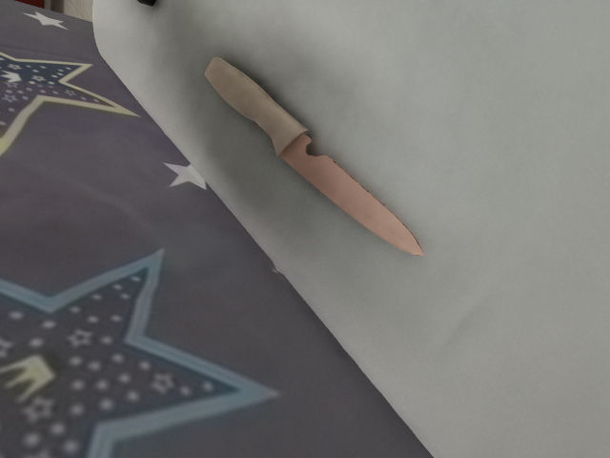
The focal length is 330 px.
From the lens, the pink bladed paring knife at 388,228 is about 18.1 centimetres away.
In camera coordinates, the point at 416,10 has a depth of 15.8 centimetres.
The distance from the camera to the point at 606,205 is 12.4 centimetres.
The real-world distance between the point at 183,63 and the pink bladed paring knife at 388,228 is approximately 23.4 centimetres.
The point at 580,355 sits 13.6 centimetres from the camera.
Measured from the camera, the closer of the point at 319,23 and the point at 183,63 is the point at 319,23.
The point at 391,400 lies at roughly 20.0 centimetres from the camera.
